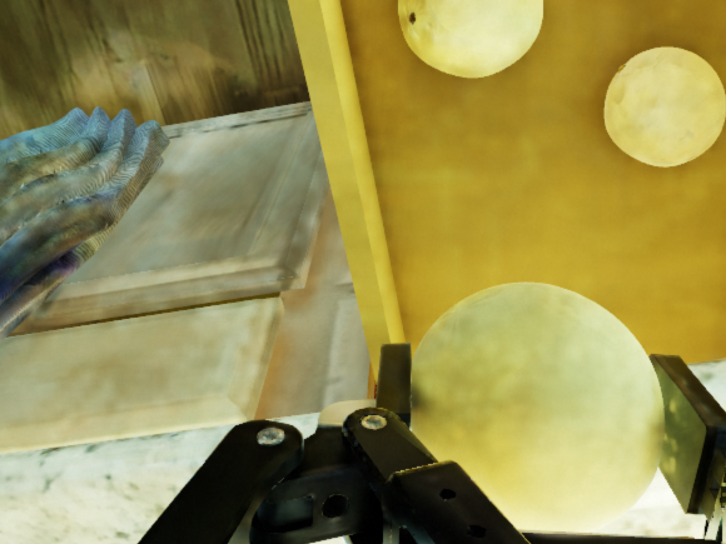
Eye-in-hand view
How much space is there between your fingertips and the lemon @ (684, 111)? 225 millimeters
